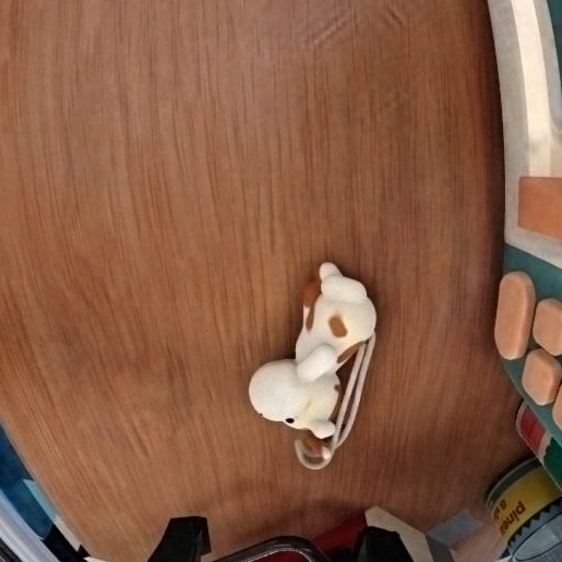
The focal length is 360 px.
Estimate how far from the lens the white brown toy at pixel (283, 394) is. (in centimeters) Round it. About 13 cm.
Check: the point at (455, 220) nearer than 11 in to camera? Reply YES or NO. YES.
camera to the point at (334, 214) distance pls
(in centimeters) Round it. About 13 cm.
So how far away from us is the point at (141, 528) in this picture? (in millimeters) About 198 mm.
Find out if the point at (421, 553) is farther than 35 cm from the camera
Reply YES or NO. NO.
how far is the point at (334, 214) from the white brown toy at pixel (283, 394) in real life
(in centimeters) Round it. About 7 cm.
